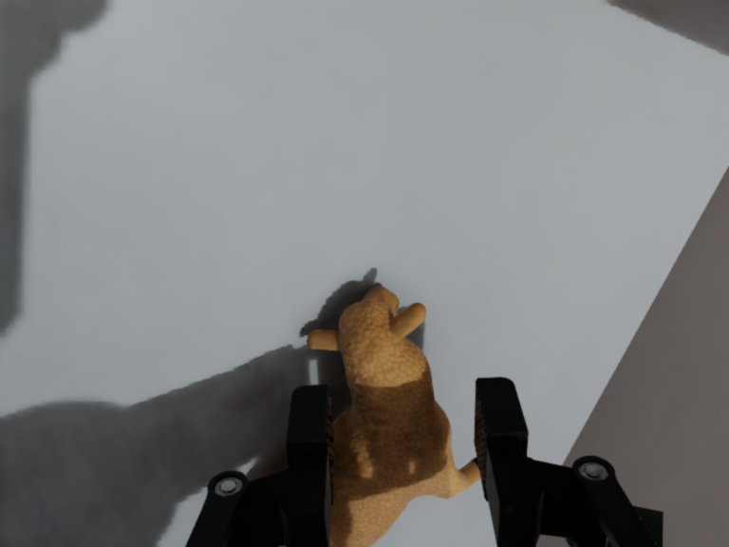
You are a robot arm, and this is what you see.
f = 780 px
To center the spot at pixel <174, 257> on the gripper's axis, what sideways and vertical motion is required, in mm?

Go 47 mm left and 38 mm up.

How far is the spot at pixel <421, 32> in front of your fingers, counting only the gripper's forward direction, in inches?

1.3 in forward.

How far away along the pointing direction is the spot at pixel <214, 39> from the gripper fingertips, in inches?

The spot at pixel <214, 39> is 0.4 in ahead.

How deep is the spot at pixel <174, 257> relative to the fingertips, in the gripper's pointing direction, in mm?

The spot at pixel <174, 257>: 6 mm.

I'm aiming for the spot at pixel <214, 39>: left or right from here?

Left, as far as I can tell.

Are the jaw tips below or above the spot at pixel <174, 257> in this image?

The jaw tips appear below the spot at pixel <174, 257> in the image.

